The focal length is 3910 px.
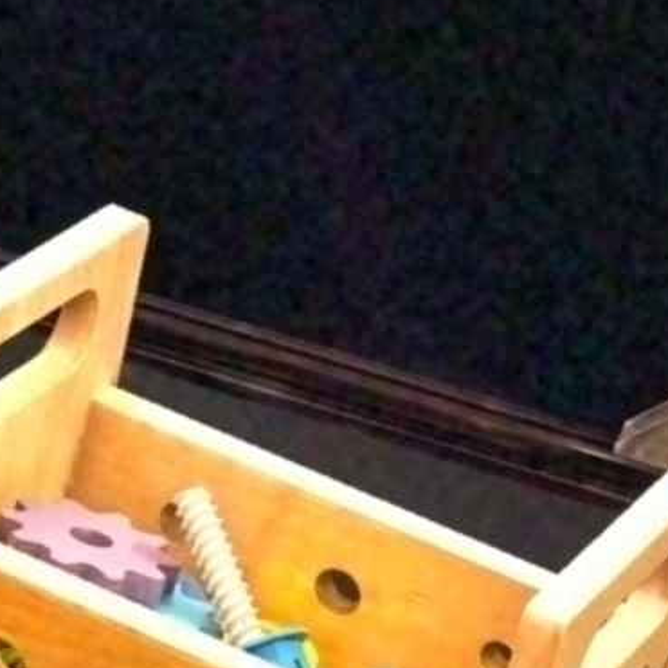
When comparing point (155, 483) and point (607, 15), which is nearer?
point (155, 483)

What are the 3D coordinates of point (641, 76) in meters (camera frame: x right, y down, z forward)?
(0.101, -0.084, 1.290)

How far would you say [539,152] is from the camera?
4.298 feet

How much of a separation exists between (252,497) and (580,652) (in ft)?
0.554

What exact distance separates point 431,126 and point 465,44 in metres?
0.032

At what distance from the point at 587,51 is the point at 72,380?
23.8 cm

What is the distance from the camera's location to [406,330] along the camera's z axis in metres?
1.352

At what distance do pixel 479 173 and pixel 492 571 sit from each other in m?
0.228

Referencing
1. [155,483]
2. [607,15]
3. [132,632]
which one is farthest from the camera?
[607,15]

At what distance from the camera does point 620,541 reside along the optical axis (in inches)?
40.77

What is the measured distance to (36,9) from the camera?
4.383 ft

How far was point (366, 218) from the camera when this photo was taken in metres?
1.336

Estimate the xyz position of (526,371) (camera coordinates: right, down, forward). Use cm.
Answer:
(6.6, 1.3, 134.7)

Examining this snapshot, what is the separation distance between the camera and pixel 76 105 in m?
1.346

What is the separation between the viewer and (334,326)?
1.360 m

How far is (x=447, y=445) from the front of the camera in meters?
1.333

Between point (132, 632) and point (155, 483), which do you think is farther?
point (155, 483)
